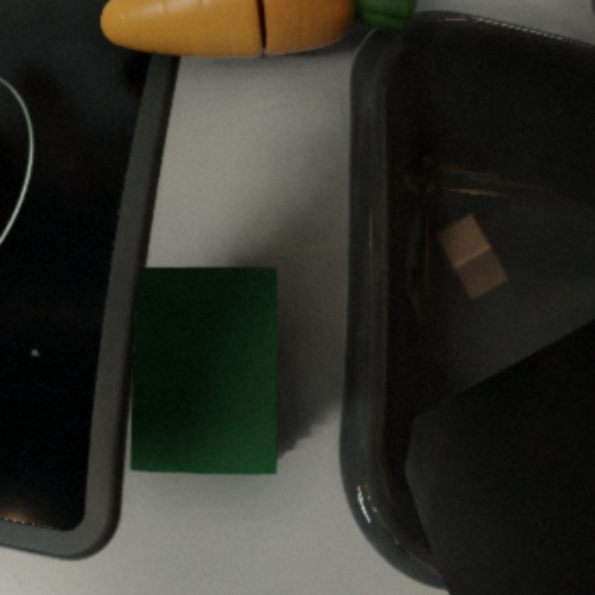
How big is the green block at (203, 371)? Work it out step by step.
True size ≈ 3.8 cm
Opposite edges: (203, 267), (203, 473)
Apparent size = 473 - 267 = 206 px
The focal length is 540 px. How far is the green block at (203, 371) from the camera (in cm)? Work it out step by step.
Distance from the camera = focal length · true size / apparent size = 540 · 3.8 / 206 = 10.0 cm
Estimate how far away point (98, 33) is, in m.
0.153
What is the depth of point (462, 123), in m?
0.191
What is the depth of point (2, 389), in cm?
12.9
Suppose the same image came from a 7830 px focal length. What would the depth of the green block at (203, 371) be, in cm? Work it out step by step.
Distance from the camera = focal length · true size / apparent size = 7830 · 3.8 / 206 = 144.4 cm
